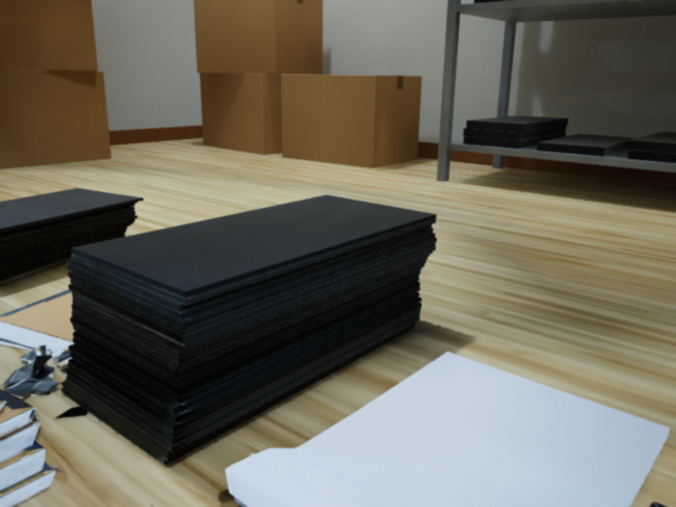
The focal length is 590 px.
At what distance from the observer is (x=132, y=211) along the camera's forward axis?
4.435 feet

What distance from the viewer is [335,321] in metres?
0.807

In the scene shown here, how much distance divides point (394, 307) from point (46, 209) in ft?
2.573

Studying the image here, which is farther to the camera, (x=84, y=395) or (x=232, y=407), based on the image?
(x=84, y=395)

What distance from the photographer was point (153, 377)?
25.56 inches

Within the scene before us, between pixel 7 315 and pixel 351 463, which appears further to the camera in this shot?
pixel 7 315

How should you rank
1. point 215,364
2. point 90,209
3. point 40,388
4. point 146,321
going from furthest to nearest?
point 90,209 → point 40,388 → point 215,364 → point 146,321

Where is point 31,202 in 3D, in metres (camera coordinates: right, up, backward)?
(-0.670, 0.112, -1.296)

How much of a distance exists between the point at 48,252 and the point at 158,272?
70.6cm

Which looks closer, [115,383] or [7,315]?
[115,383]

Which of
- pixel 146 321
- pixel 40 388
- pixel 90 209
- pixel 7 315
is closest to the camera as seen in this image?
pixel 146 321

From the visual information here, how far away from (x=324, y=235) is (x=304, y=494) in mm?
345

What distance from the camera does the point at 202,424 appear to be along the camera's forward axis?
63.5cm

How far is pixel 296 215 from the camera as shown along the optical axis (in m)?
0.896

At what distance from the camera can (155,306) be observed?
23.69 inches

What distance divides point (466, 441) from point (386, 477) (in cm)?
11.4

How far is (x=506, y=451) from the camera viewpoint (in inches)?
25.06

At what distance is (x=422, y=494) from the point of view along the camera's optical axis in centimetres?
56.6

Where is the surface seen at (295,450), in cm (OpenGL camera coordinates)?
(-4.5, -20.6, -62.2)

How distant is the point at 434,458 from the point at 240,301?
0.858 feet

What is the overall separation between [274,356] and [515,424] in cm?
29.4

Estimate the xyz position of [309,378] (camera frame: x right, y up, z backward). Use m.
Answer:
(-0.037, -0.159, -0.759)

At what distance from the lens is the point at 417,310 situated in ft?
3.096
